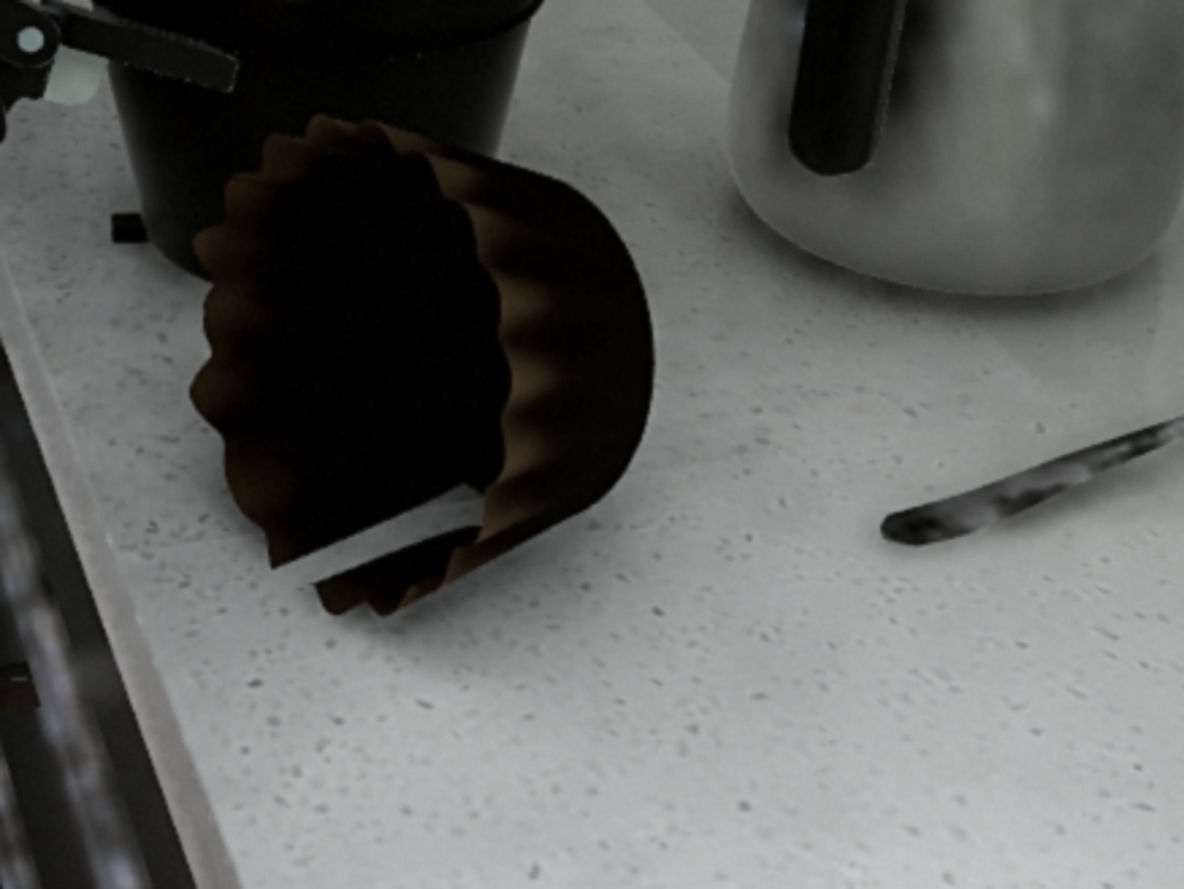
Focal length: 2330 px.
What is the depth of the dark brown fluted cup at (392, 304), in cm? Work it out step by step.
Actual size ≈ 11.4 cm
Edges: (302, 138), (522, 544)
Size in pixels = √((522 - 302)² + (544 - 138)²) = 462 px
Depth = focal length · actual size / size in pixels = 2330 · 11.4 / 462 = 57.5 cm
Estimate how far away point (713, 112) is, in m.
0.851
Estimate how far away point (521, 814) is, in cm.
50.5
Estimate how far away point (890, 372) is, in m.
0.696
